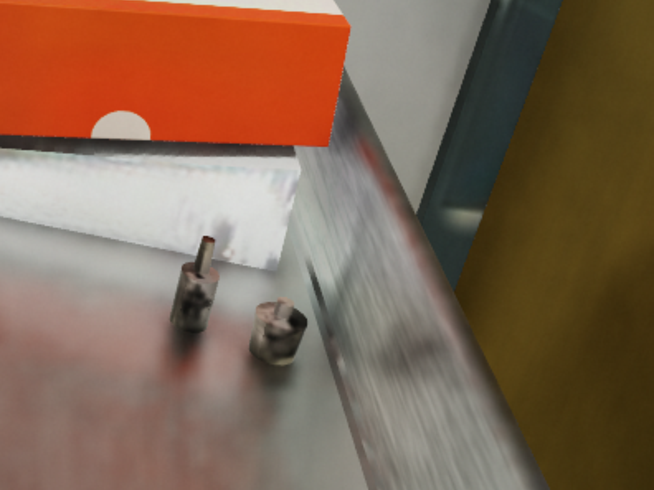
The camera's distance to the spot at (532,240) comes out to forty-eight inches.
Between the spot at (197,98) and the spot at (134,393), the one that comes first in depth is the spot at (134,393).
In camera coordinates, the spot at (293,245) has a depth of twenty-one inches.
